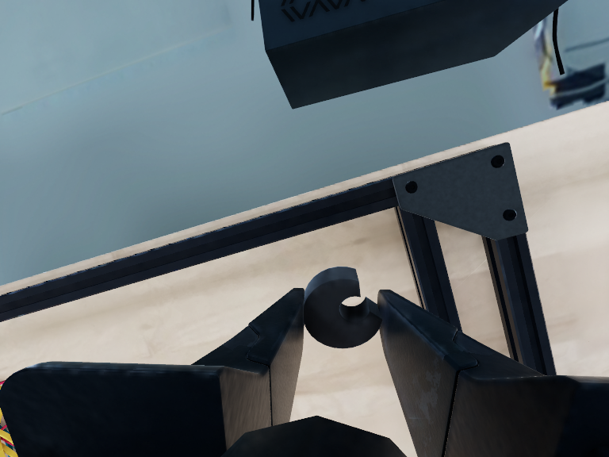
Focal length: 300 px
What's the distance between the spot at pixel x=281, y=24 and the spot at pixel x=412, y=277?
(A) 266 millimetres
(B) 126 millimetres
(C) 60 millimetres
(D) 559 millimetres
(D) 559 millimetres
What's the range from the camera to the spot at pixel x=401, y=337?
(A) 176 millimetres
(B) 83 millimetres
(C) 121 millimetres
(B) 83 millimetres
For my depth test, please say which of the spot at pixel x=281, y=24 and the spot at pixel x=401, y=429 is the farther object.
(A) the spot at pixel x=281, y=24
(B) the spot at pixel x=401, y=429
(A) the spot at pixel x=281, y=24
